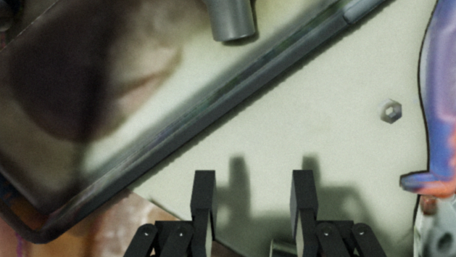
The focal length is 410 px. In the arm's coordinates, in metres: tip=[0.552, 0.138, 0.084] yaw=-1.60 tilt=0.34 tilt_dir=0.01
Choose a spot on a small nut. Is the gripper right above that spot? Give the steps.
Small nut: at (382, 109)
Where the gripper would land: (254, 141)
Error right in the picture ~ 0.058 m
Error up in the picture ~ 0.018 m
Picture right, in the arm's axes = (cos(yaw), sin(yaw)) = (cos(-1.60), sin(-1.60)) = (-0.029, -1.000)
Picture up, in the arm's axes = (-sin(yaw), cos(yaw)) = (1.000, -0.029)
Move = error right * picture right + error up * picture up = 0.058 * (-0.029, -1.000) + 0.018 * (1.000, -0.029) = (0.016, -0.059) m
New position = tip + move = (0.552, 0.138) + (0.016, -0.059) = (0.568, 0.079) m
Length of the move = sqrt(0.016**2 + (-0.059)**2) = 0.061 m
Lined up (within 0.02 m)? 0.061 >= 0.02, so no
